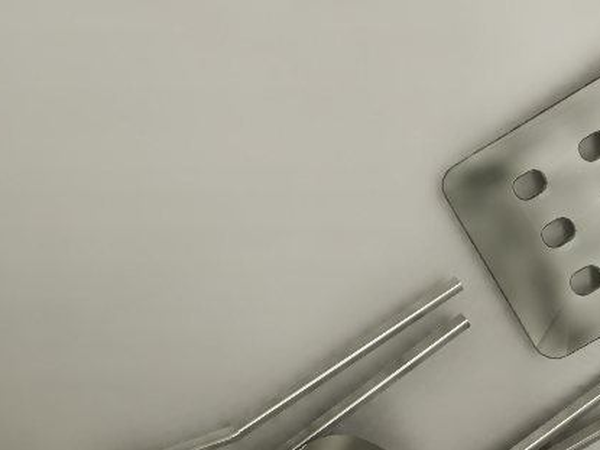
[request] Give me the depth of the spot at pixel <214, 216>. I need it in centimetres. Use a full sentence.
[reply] The distance between the lens and the spot at pixel <214, 216> is 13.9 centimetres.
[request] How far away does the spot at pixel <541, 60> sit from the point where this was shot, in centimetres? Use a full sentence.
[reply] Measured from the camera, the spot at pixel <541, 60> is 14.1 centimetres away.
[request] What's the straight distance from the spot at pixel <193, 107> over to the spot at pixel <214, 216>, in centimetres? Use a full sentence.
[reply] From the spot at pixel <193, 107> to the spot at pixel <214, 216> it is 1.4 centimetres.
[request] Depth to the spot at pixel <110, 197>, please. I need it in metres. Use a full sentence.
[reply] The range from the camera to the spot at pixel <110, 197> is 0.139 metres.
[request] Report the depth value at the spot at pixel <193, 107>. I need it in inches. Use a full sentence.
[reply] The distance from the camera to the spot at pixel <193, 107> is 5.5 inches.
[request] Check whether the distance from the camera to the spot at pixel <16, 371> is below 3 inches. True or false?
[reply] false
